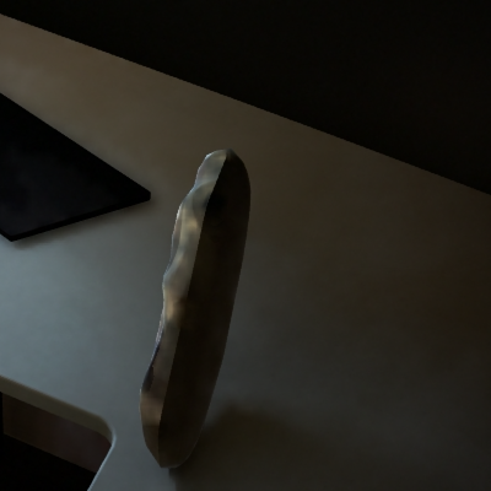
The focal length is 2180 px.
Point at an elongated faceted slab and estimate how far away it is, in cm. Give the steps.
Location: (194, 286)
Edges: (162, 467), (227, 148)
Apparent size = √((227 − 162)² + (467 − 148)²) = 326 px
Actual size ≈ 26.9 cm
Depth = focal length × actual size / apparent size = 2180 × 26.9 / 326 = 179.9 cm
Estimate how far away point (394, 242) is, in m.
2.011
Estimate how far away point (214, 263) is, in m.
1.761
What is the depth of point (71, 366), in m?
1.899
